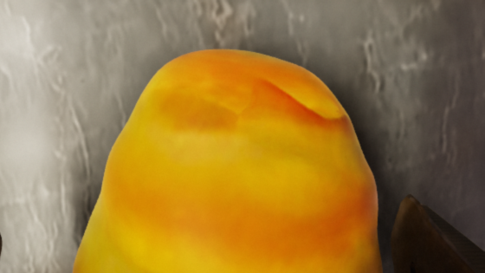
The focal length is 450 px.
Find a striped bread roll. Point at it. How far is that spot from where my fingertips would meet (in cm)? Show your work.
Where the fingertips would meet: at (195, 228), depth ~ 10.2 cm
Striped bread roll: at (203, 202), depth ~ 7.8 cm
Ahead = object depth - fingertip depth = 7.8 - 10.2 = -2.4 cm
Right of the fingertips ~ 0.2 cm
Down from the fingertips ~ -0.7 cm
Total distance = sqrt(ahead**2 + right**2 + down**2) = sqrt((-2.4)**2 + 0.2**2 + (-0.7)**2) = 2.5 cm
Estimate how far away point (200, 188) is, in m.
0.079
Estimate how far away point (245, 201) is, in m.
0.077
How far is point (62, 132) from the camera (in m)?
0.124
